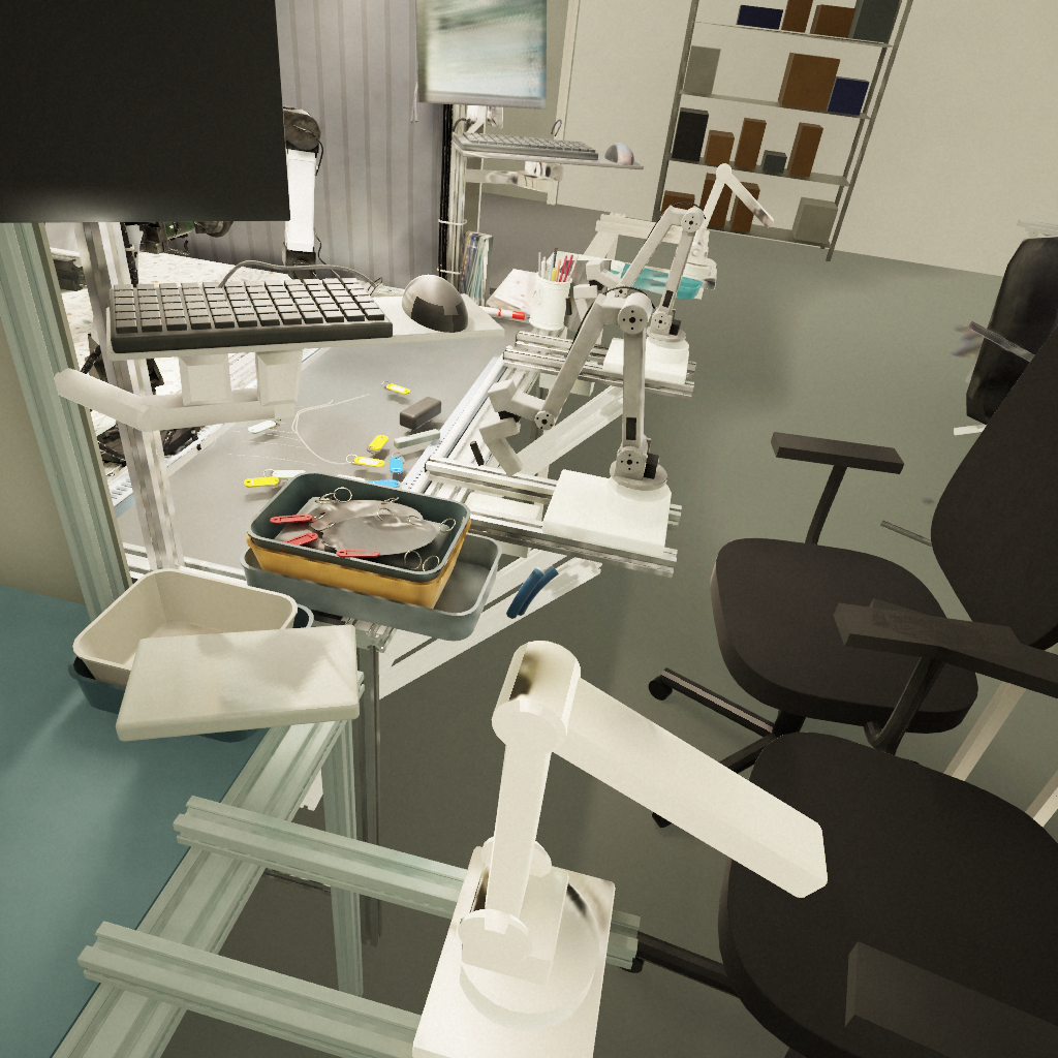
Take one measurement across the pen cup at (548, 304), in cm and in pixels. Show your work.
Real span ≈ 11.2 cm
Edge pixels: (544, 329), (553, 282)
Span in pixels = sqrt((553 - 544)^2 + (329 - 282)^2) = 48 px
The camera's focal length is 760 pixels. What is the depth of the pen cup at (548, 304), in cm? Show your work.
Distance = focal length * real span / span in pixels = 760 * 11.2 / 48 = 177.3 cm
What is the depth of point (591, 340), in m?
0.97
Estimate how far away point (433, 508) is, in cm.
99.1
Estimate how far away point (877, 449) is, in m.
1.61
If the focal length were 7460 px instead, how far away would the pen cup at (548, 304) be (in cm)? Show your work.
Distance = focal length * real span / span in pixels = 7460 * 11.2 / 48 = 1740.7 cm
